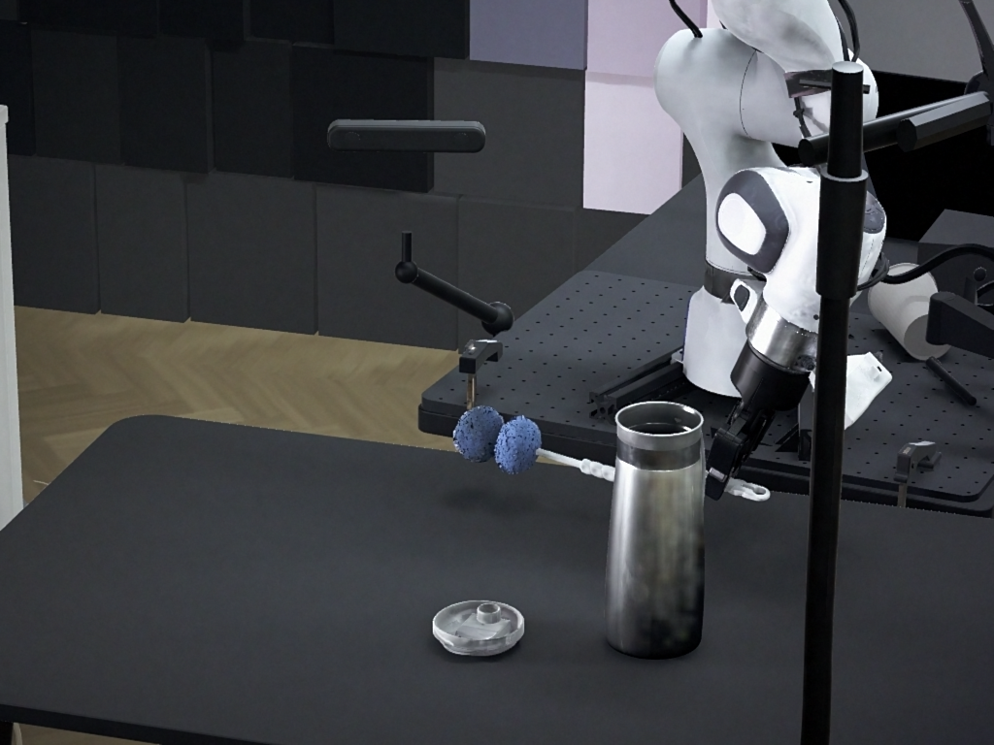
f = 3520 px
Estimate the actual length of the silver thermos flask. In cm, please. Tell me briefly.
Somewhere around 24 cm.
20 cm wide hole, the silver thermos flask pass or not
Yes
